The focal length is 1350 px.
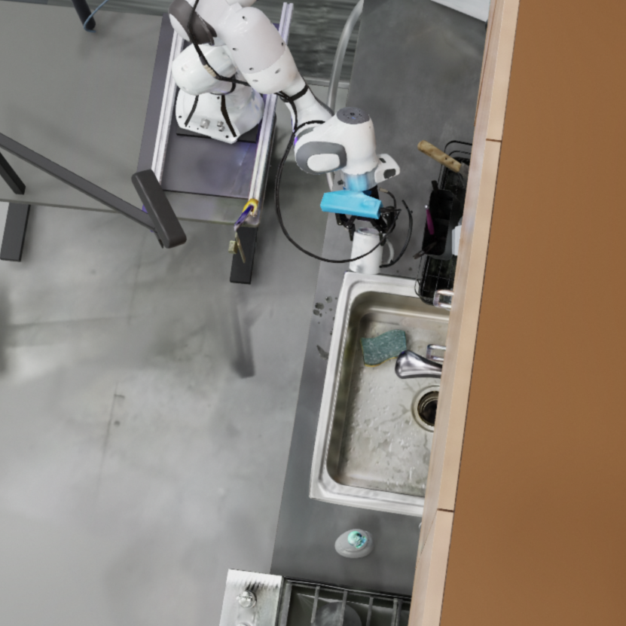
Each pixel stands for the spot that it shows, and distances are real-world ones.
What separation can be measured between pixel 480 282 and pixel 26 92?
216.8cm

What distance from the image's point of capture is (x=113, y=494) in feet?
13.148

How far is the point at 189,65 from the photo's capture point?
9.987ft

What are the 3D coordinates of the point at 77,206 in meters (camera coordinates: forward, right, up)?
(3.404, -0.595, 0.270)

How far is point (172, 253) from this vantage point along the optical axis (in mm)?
4186

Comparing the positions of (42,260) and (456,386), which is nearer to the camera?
(456,386)

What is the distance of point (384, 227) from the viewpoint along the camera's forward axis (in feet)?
10.081

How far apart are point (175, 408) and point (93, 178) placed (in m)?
0.912

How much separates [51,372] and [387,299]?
129.2 centimetres

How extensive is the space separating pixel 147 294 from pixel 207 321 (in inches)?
8.19

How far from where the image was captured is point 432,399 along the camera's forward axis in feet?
10.924

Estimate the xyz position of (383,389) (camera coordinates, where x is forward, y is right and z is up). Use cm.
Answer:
(330.2, 17.2, -18.6)

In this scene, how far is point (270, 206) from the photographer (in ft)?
13.809

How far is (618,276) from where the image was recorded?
1.598 meters

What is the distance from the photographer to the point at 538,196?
5.340ft

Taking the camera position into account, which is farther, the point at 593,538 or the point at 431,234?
the point at 431,234

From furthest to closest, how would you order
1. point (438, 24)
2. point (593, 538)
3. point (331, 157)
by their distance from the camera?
point (438, 24)
point (331, 157)
point (593, 538)
